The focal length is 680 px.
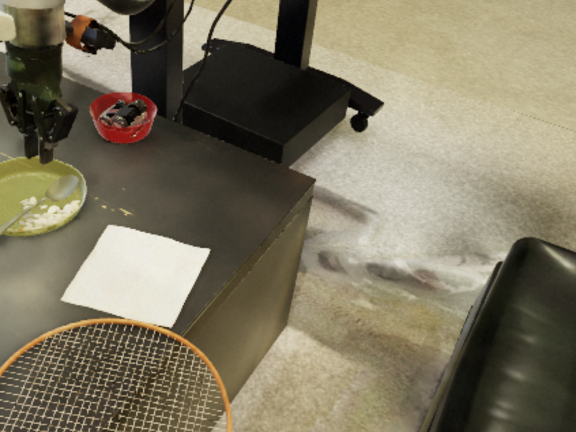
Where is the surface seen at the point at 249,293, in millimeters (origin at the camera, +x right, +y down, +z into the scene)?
(-63, 128, 1122)

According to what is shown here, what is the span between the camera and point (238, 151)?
124.9 centimetres

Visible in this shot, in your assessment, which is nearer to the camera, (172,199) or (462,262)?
(172,199)

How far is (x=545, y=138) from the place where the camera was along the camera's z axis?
221.9cm

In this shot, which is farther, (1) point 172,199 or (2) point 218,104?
(2) point 218,104

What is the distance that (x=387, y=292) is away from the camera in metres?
1.598

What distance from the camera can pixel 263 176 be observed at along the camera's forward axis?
1202 mm

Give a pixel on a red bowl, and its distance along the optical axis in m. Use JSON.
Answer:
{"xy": [142, 130], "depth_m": 1.205}

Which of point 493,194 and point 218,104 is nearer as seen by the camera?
point 218,104

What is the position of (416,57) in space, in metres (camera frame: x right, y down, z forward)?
(0.461, -0.571, 2.531)

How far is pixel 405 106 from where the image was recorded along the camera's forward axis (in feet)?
7.397

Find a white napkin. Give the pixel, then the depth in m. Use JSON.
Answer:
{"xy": [160, 265], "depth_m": 1.000}

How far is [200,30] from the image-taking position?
97.65 inches

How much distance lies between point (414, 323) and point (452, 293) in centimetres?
15.2

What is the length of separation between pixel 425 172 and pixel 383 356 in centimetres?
71.7

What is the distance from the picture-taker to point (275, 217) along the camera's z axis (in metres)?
1.122

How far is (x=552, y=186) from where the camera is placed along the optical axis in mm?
2025

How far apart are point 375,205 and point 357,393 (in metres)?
0.622

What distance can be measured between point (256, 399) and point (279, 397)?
47mm
